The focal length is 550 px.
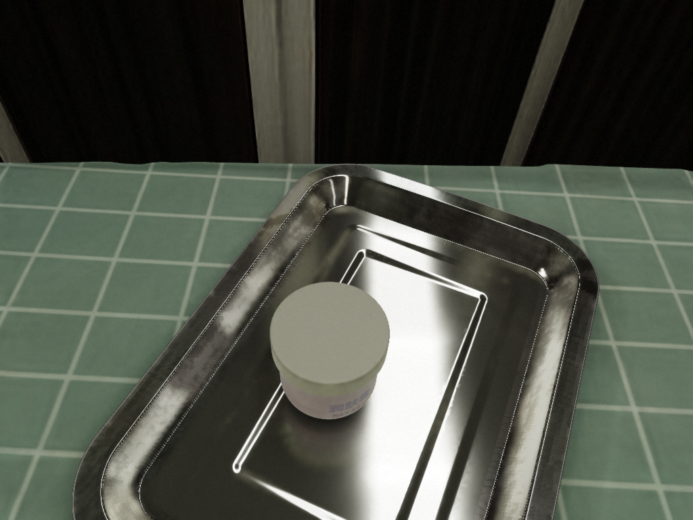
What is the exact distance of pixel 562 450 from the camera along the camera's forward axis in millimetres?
243

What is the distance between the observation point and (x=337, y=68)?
1.788 feet

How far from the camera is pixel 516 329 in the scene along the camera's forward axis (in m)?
0.30

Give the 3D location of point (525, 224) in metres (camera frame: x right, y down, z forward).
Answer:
(0.108, -0.021, 0.331)

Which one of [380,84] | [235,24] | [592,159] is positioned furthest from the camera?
[592,159]

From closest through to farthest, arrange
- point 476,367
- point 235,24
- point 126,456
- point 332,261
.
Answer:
point 126,456
point 476,367
point 332,261
point 235,24

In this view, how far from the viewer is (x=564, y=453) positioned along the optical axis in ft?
0.79

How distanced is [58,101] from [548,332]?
0.69 meters

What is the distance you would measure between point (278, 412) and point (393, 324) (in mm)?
78

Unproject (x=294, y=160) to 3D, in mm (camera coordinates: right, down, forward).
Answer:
(-56, -108, 595)

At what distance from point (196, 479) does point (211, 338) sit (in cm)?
6.7

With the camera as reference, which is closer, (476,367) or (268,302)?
(476,367)

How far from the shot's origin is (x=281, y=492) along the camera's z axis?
0.794 feet

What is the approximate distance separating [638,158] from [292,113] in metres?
0.56

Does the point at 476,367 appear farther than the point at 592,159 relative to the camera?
No

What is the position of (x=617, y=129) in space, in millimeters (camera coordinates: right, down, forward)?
(408, -196, 829)

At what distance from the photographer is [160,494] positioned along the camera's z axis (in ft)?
0.79

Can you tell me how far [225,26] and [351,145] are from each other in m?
0.20

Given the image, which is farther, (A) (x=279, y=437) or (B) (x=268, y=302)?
(B) (x=268, y=302)

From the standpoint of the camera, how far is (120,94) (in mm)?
649

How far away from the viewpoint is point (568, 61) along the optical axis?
2.734 ft

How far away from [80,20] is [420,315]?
52.2cm

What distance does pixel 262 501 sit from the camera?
239mm
